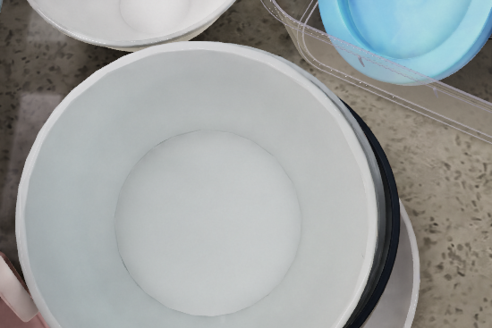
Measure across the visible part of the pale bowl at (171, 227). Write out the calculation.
Physical size ≈ 15.1 cm
Opposite edges: (15, 221), (377, 221)
Size in the image = 377 − 15 = 362 px
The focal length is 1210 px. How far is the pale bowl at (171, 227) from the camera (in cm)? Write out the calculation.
Depth = focal length × physical size / size in the image = 1210 × 15.1 / 362 = 50.5 cm
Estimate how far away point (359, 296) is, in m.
0.51
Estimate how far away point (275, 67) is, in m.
0.51
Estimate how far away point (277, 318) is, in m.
0.55
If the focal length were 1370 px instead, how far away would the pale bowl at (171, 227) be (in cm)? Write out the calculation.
Depth = focal length × physical size / size in the image = 1370 × 15.1 / 362 = 57.1 cm
